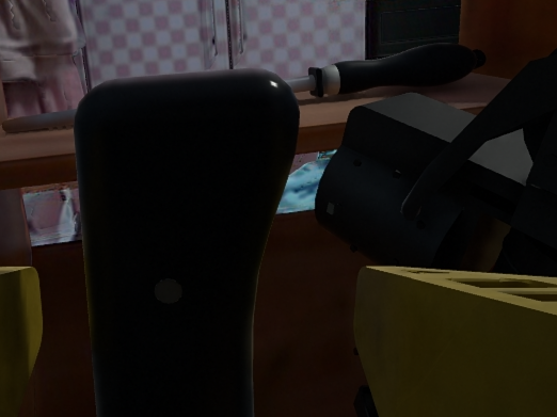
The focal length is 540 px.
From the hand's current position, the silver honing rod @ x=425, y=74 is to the right.
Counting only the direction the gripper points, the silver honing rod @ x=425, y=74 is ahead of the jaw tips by 0.261m.
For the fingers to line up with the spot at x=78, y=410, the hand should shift 0.081m to the left.
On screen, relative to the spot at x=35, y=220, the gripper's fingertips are lower.
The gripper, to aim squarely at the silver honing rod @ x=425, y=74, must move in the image up.
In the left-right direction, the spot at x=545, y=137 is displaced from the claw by 0.090m to the right.
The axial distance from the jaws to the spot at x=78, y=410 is 0.218m.
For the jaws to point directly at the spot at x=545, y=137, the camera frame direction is up.
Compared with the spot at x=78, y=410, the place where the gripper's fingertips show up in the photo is higher.
